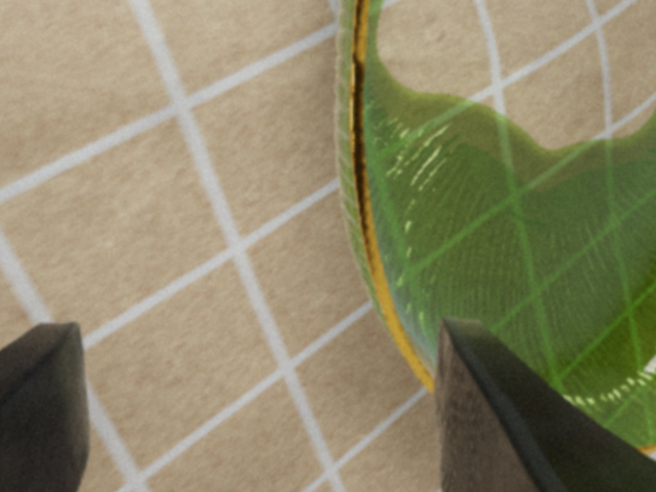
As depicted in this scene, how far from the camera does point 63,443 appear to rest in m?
0.113

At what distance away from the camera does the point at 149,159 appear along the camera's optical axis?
172 mm

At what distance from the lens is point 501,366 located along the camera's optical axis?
103 millimetres

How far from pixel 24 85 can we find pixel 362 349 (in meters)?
0.119

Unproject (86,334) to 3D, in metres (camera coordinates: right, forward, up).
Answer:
(-0.054, 0.175, -0.020)

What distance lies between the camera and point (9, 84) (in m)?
0.149

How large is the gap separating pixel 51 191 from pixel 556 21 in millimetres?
161

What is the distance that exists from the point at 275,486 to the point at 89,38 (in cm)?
12.9

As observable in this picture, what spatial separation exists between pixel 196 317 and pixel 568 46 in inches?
5.66

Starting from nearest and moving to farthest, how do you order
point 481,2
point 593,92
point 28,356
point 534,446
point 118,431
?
point 534,446 → point 28,356 → point 118,431 → point 481,2 → point 593,92

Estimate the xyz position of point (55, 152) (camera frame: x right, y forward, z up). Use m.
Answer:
(-0.056, 0.160, 0.019)

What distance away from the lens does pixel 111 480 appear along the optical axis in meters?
0.187

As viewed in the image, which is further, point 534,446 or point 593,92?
point 593,92

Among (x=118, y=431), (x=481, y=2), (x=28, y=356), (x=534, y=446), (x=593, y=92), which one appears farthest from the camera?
(x=593, y=92)

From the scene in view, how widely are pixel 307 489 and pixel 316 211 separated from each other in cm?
8.1

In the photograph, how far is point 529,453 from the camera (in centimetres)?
8.1

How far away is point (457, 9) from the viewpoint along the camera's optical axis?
0.705 feet

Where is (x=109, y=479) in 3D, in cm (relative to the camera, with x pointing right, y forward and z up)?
(-5.2, 18.6, -5.5)

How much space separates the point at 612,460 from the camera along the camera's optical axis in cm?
8.1

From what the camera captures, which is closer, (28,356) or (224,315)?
(28,356)

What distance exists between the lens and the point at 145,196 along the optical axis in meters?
0.175

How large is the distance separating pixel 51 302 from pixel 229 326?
46 mm

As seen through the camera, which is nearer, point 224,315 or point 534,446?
point 534,446
